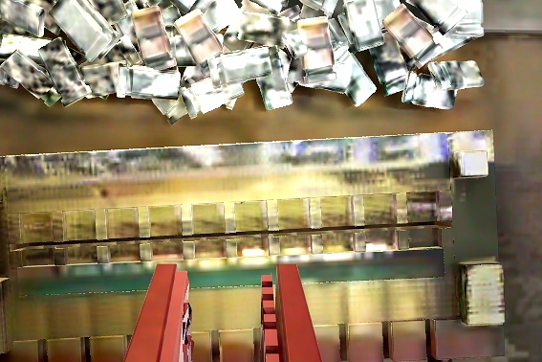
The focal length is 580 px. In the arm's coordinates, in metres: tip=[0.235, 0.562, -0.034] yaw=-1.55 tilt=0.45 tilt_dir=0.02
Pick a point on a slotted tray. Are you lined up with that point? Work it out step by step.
Slotted tray: pixel (453, 275)
Going straight down, the gripper lands at: (231, 281)
Offset right in the picture ≈ 0.061 m
Offset up in the picture ≈ 0.002 m
Picture right, in the arm's axes = (cos(yaw), sin(yaw)) = (cos(-1.55), sin(-1.55)) = (0.021, -1.000)
Picture up, in the arm's axes = (-sin(yaw), cos(yaw)) = (1.000, 0.021)
Move = offset right * picture right + offset up * picture up = 0.061 * (0.021, -1.000) + 0.002 * (1.000, 0.021) = (0.003, -0.061) m
Goal = tip + move = (0.235, 0.562) + (0.003, -0.061) = (0.238, 0.501) m
Length of the move = sqrt(0.003^2 + (-0.061)^2) = 0.061 m
Lined up (within 0.02 m)? 0.061 >= 0.02, so no
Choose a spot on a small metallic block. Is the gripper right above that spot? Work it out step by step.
Small metallic block: pixel (197, 33)
Going straight down, the gripper lands at: (231, 281)
Offset right in the picture ≈ -0.009 m
Offset up in the picture ≈ 0.067 m
Picture right, in the arm's axes = (cos(yaw), sin(yaw)) = (cos(-1.55), sin(-1.55)) = (0.021, -1.000)
Picture up, in the arm's axes = (-sin(yaw), cos(yaw)) = (1.000, 0.021)
Move = offset right * picture right + offset up * picture up = -0.009 * (0.021, -1.000) + 0.067 * (1.000, 0.021) = (0.067, 0.010) m
Goal = tip + move = (0.235, 0.562) + (0.067, 0.010) = (0.302, 0.572) m
Length of the move = sqrt(0.067^2 + 0.010^2) = 0.068 m
Lined up (within 0.02 m)? 0.068 >= 0.02, so no
